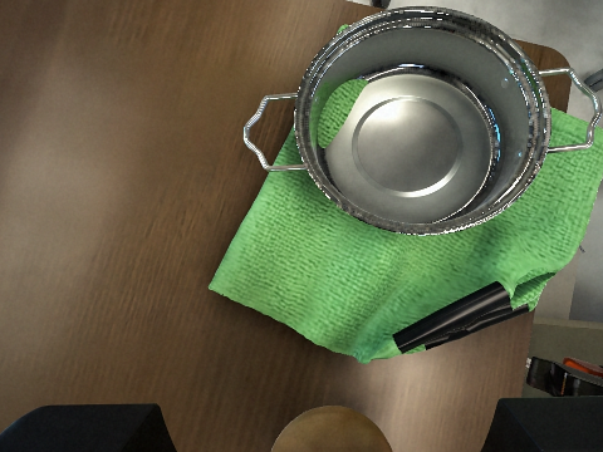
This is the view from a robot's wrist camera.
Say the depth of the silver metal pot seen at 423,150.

Relative to the camera, the silver metal pot seen at 423,150 sits at a depth of 14.4 cm.

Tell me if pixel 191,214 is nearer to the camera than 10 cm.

No.

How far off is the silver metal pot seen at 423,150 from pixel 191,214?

Measured in 3D, the distance from pixel 191,214 to the silver metal pot seen at 423,150 is 12.2 cm.

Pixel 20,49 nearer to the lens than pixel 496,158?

No.

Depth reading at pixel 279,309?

Pixel 279,309 appears at a camera distance of 15.1 cm.

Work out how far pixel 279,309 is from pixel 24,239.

From pixel 279,309 to pixel 24,239 it is 13.7 cm.

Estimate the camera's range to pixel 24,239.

The camera sees pixel 24,239 at a depth of 17.5 cm.

